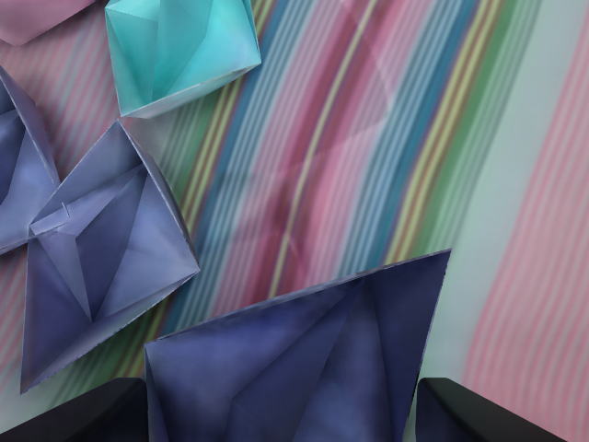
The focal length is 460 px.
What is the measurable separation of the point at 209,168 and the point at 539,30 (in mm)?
111

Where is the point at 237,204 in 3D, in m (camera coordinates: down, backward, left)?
(-0.005, -0.138, 0.017)

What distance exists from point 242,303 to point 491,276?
0.074 meters

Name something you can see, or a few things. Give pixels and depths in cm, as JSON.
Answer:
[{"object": "lavender paper boat", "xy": [113, 261], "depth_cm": 12.9}]

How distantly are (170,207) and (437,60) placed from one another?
0.300ft

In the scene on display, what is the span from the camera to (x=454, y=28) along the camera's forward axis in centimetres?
14.4

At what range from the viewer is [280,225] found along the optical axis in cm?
13.8

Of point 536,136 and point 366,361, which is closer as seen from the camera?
point 366,361

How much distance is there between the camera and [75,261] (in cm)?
13.0

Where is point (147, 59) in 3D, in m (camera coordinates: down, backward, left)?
(-0.048, -0.138, 0.044)

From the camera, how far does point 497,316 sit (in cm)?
13.6

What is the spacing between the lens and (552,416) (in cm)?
13.2

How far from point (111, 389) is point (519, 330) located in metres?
0.117

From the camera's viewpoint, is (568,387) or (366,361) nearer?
(366,361)

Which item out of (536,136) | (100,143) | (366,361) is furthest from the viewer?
(536,136)

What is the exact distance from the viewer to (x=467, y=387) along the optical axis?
0.442ft

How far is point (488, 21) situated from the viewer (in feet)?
0.473

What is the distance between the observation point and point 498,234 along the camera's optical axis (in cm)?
13.7
